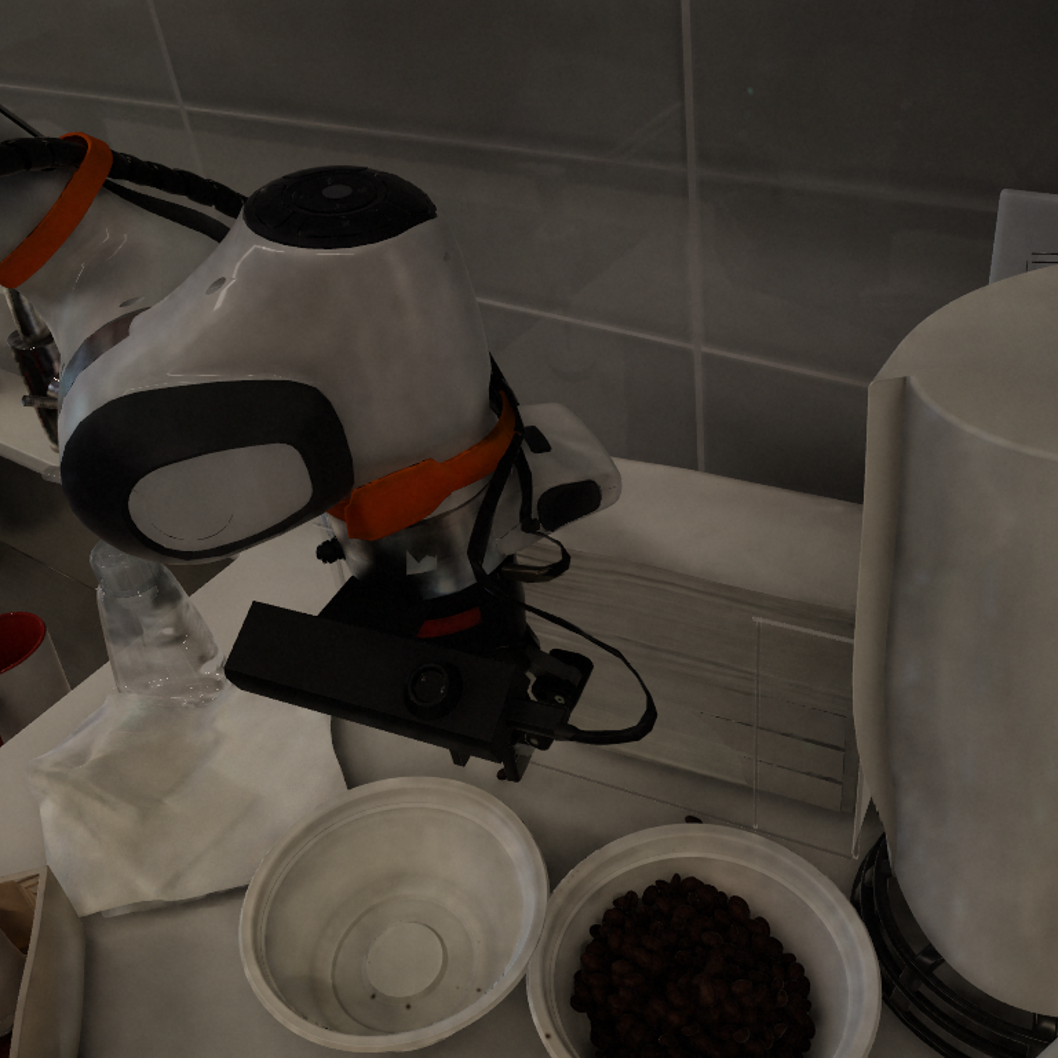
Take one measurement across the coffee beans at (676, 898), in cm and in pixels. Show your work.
Actual size ~ 3.4 cm
Edges: (655, 885), (716, 922)
Size in pixels = sqrt((716 - 655)**2 + (922 - 885)**2) = 71 px
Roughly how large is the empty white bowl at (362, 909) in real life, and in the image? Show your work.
Actual size ~ 15.4 cm
Edges: (256, 997), (531, 832)
Size in pixels = sqrt((531 - 256)**2 + (997 - 832)**2) = 321 px
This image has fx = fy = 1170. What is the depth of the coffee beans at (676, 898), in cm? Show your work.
Distance from the camera = focal length * actual size / size in pixels = 1170 * 3.4 / 71 = 56.0 cm
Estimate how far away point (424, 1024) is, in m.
0.580
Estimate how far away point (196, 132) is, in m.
0.828
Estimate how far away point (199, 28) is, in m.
0.764
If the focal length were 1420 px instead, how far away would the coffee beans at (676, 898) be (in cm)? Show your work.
Distance from the camera = focal length * actual size / size in pixels = 1420 * 3.4 / 71 = 68.0 cm
